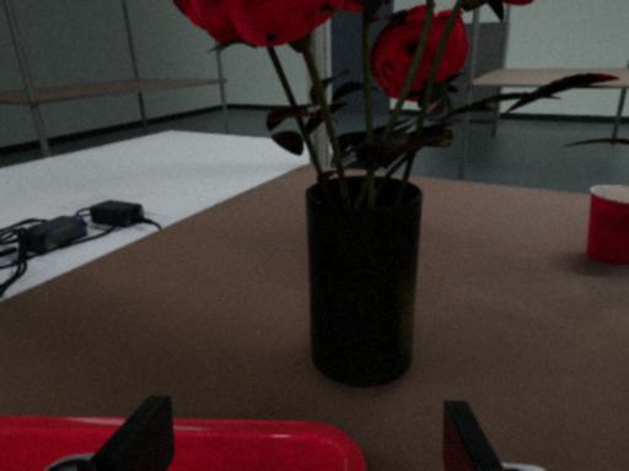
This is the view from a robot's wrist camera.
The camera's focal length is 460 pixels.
Q1. Give the 3D distance separating the spot at pixel 161,285 and the power brick near 53,231. (in inches)
A1. 9.8 inches

Q2. Estimate depth: the power brick near 53,231. (in inches)
A2. 27.3 inches

Q3. Please give distance of the spot at pixel 227,448 from the spot at pixel 541,318. (in inches)
A3. 13.7 inches

Q4. Depth to the spot at pixel 541,318, please. (in inches)
A4. 18.9 inches

Q5. Range to the spot at pixel 226,337 in inches?
A5. 18.2 inches

Q6. Determine whether the spot at pixel 381,195 is positioned farther from the camera than the spot at pixel 570,218. True or false?
A6. false

